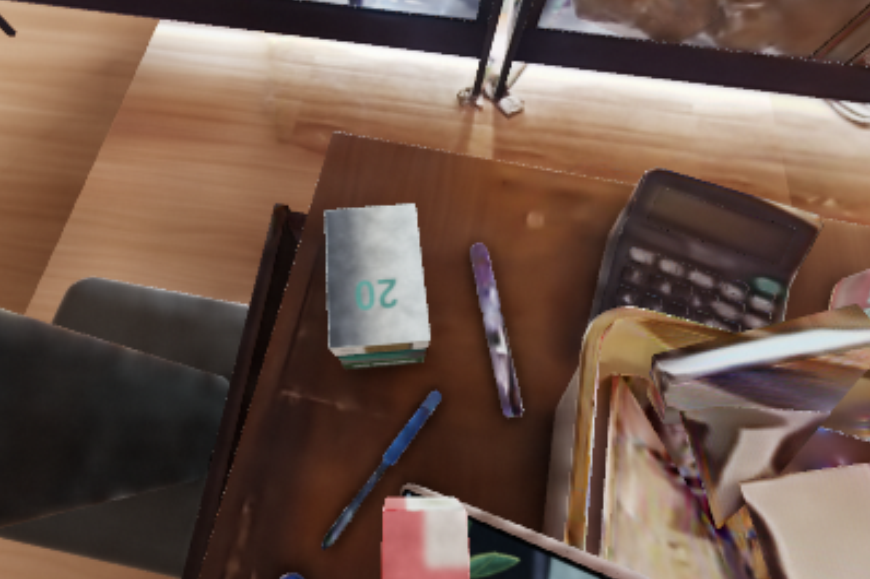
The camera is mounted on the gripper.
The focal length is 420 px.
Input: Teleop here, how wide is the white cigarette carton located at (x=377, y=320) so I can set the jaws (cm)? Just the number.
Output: 5.6
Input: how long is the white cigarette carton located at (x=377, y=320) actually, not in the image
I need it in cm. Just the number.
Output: 8.7
